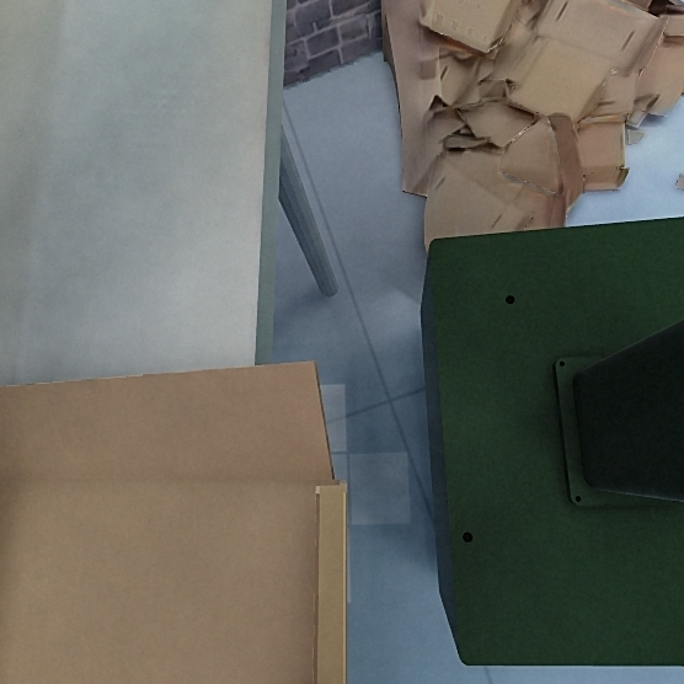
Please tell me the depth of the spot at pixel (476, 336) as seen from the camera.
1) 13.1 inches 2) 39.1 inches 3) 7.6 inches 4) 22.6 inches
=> 4
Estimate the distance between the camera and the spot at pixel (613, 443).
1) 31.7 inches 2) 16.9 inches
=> 2
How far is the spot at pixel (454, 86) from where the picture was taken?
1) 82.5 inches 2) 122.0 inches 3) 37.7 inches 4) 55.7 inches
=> 3
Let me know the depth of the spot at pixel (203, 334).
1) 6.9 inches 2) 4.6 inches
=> 1
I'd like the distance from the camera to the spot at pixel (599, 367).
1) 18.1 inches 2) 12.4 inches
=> 1
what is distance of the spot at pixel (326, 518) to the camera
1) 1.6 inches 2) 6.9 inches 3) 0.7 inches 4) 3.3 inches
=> 4
